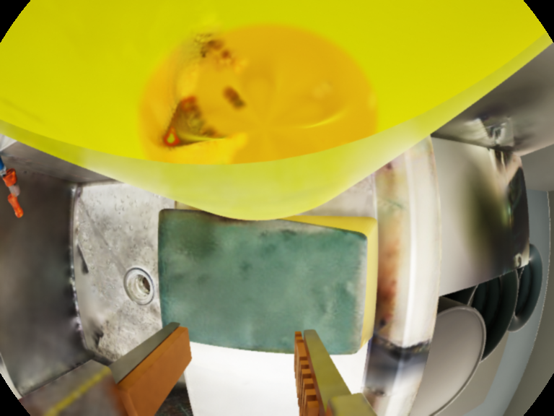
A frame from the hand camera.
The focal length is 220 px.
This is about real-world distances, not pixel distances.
straight-line distance point (298, 122) to point (128, 256):
0.49m
point (128, 256)/point (298, 122) farther from lens:
Point (128, 256)
farther object (point (293, 84) | point (315, 278)):
Point (293, 84)
point (99, 269) camera range:
0.42m
camera depth of point (239, 361):
0.12m
range to point (100, 194):
0.43m
point (239, 361)–point (100, 194) distance:
0.53m
